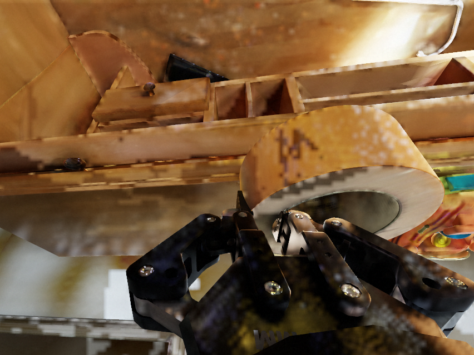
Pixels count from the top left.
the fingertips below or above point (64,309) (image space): above
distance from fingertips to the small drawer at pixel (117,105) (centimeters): 35.0
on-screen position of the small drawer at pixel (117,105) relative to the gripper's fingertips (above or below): above
